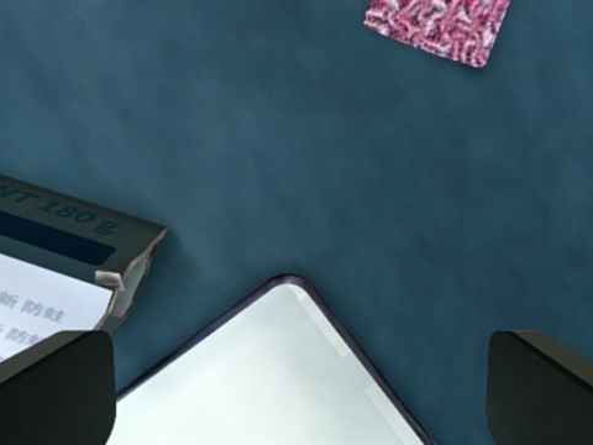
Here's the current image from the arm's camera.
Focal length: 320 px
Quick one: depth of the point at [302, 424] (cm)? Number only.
14.9
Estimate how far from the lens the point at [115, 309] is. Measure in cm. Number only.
15.2
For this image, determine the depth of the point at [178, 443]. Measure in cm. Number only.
15.3
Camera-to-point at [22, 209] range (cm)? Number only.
13.1
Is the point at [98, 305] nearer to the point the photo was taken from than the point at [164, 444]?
yes
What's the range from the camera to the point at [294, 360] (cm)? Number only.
14.7
